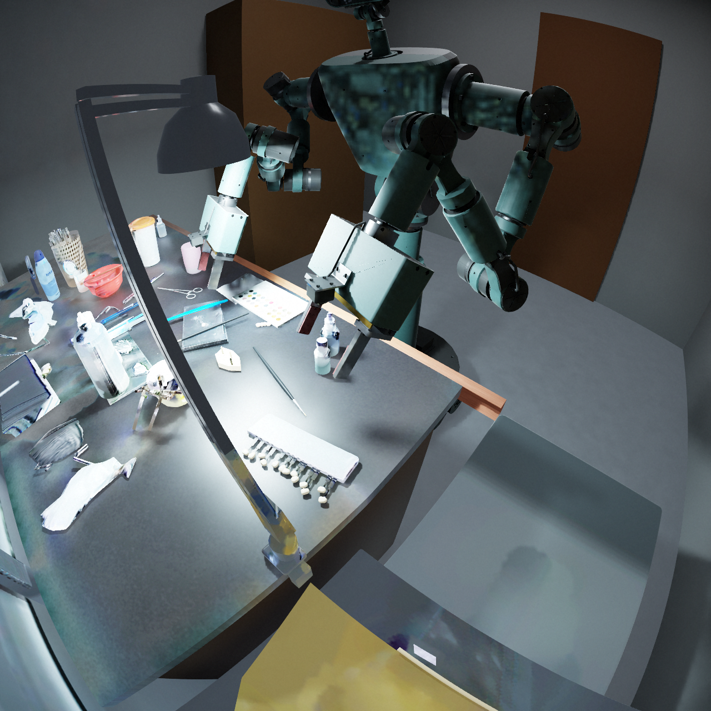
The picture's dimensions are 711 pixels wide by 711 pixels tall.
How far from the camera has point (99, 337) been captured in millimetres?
443

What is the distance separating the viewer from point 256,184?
1.960 metres

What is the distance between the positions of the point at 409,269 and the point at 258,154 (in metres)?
0.424

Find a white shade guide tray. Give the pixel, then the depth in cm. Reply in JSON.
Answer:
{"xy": [293, 436], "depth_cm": 47.4}

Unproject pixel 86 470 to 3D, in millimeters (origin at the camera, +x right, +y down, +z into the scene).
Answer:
(-377, 161, 392)

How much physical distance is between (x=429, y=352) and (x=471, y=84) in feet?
3.300

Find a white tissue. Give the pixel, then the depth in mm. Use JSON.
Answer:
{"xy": [78, 499], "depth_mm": 357}

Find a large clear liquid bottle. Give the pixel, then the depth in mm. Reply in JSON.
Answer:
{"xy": [95, 363], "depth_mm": 451}

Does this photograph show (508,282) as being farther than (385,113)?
No

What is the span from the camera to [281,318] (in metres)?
0.679

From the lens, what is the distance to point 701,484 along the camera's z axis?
39.14 inches

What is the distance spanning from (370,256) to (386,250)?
0.022 meters

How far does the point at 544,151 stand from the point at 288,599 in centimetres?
82.4

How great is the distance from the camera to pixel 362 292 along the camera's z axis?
36.5 centimetres

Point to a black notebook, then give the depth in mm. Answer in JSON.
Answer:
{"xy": [33, 389], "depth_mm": 465}

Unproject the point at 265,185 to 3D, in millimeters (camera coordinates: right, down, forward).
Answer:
(-555, -1047, 2008)

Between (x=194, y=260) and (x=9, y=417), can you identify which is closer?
(x=9, y=417)

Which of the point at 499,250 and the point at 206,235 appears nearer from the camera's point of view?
the point at 499,250

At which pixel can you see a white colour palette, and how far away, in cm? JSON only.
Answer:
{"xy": [272, 302], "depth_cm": 72.2}

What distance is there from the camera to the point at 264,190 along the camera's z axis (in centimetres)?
202.5

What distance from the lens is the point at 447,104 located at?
53.8 centimetres

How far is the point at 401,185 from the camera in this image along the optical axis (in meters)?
0.342
